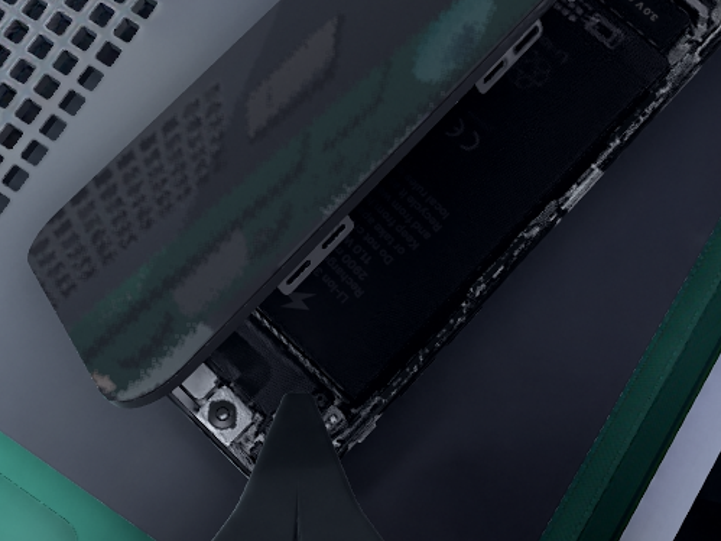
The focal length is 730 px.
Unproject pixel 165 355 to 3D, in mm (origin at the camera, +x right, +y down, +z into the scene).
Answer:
(-24, 11, 90)

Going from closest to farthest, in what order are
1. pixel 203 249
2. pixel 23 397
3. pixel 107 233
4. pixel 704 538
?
pixel 203 249 < pixel 107 233 < pixel 23 397 < pixel 704 538

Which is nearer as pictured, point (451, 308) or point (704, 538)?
point (451, 308)

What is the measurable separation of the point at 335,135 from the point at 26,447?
9.3 centimetres

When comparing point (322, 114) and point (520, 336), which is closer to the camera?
point (322, 114)

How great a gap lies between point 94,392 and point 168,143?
53 millimetres

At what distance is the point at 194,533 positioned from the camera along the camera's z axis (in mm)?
143

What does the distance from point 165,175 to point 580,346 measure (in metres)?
0.09

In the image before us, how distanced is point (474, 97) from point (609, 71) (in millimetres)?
29

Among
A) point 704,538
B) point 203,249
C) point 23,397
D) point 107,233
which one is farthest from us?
point 704,538

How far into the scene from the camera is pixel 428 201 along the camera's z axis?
152 millimetres

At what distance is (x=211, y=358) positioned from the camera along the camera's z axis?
0.14m

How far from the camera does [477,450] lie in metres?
0.15

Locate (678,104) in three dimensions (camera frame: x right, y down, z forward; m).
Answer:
(0.070, -0.036, 0.168)

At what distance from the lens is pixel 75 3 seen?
0.17 metres

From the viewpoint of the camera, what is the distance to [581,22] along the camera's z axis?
163 millimetres

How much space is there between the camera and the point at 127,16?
0.16 meters

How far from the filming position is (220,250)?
10.0 centimetres

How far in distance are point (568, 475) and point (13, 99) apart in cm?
14.2

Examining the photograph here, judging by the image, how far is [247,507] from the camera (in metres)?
0.09

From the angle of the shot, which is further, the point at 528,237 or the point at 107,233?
the point at 528,237

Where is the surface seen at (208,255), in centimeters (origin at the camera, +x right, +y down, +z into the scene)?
(-2.1, -0.2, 10.1)

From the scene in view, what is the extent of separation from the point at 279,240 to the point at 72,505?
3.45 inches
